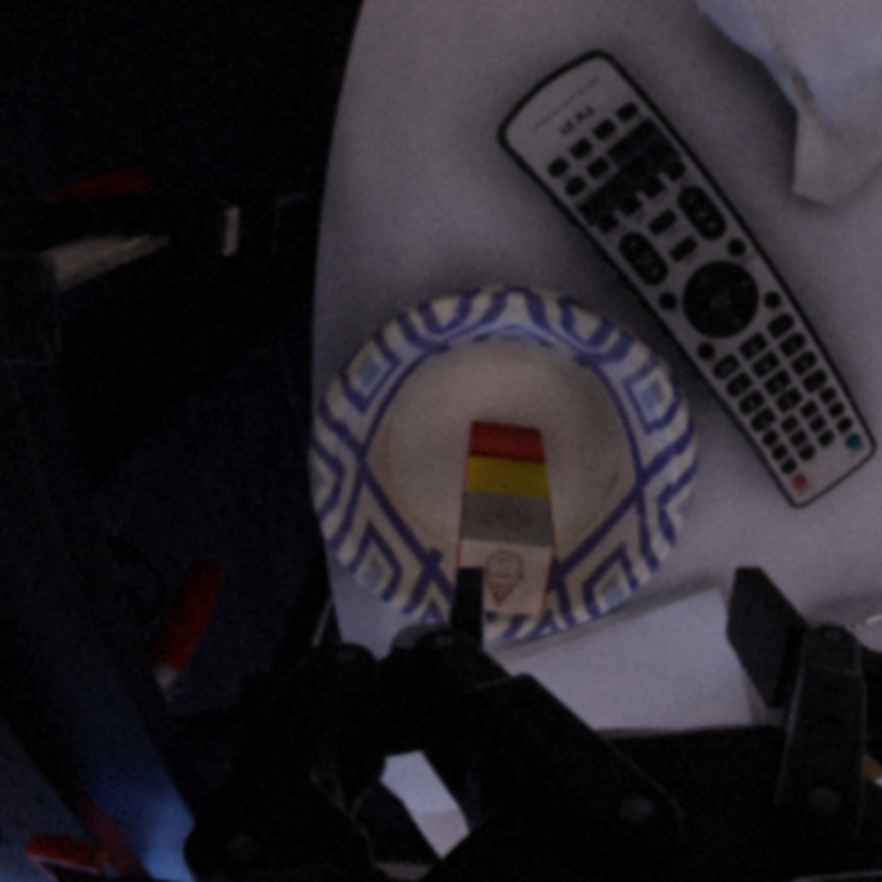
To be in line with the letter block seen at (504, 543), the fingertips should slide 1.1 inches left.
Reaching the surface at (180, 614) means the fingers travel 7.3 inches left, 2.7 inches down and 4.2 inches forward.
For the fingers to line up with the surface at (616, 485), the hand should shift 0.9 inches right.
Projected onto the approach axis, the distance from the fingertips to the letter block seen at (504, 543) comes to 1.0 inches.
